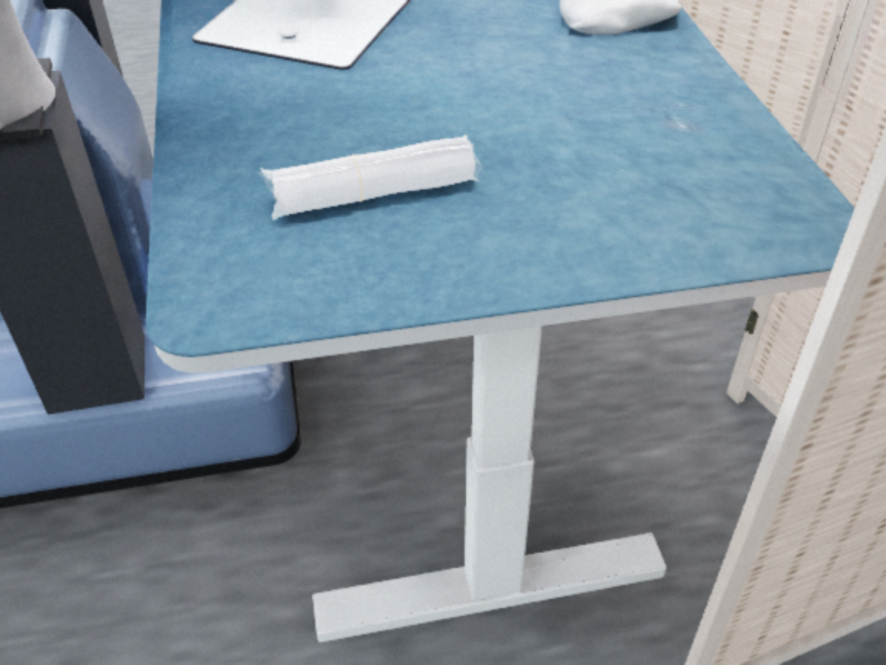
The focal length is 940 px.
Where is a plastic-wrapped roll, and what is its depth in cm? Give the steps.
Position in the image: (383, 176)
Endpoints: (272, 193), (475, 154)
Size in pixels = sqrt((475 - 272)^2 + (193 - 154)^2) = 207 px
True size ≈ 21.9 cm
Distance = focal length * true size / size in pixels = 940 * 21.9 / 207 = 99.4 cm
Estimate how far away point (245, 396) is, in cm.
148.0
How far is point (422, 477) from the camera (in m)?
1.659
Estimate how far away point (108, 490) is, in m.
1.564
